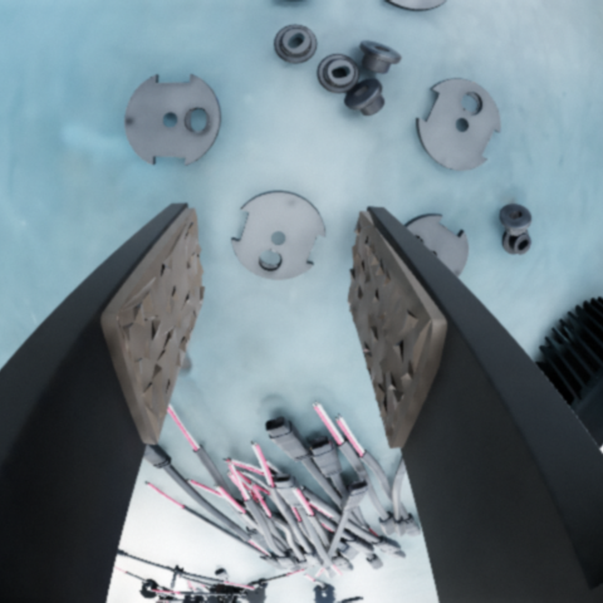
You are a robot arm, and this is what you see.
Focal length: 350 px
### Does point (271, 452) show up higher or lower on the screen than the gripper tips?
lower

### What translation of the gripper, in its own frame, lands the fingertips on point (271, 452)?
4 millimeters left, 95 millimeters down, 12 millimeters forward

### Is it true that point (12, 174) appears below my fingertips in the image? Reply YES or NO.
NO

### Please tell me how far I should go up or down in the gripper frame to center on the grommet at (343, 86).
40 millimeters up

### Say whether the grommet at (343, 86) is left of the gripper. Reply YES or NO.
NO

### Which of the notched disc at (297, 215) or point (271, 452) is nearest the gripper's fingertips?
the notched disc at (297, 215)

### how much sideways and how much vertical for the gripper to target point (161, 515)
76 millimeters left, 172 millimeters down

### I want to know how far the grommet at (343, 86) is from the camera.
69 millimeters

